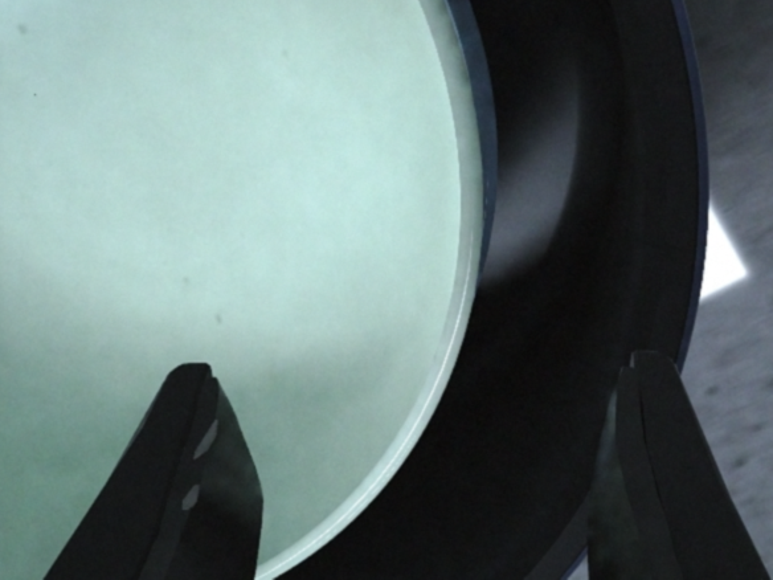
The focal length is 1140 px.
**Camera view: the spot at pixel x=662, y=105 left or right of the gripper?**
Pretty sure it's right.

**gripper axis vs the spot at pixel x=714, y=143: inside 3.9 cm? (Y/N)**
N

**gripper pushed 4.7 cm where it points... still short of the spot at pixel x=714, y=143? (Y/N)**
Y

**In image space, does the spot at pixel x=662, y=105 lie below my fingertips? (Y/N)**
N.

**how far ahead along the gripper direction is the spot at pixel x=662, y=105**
4.1 cm.

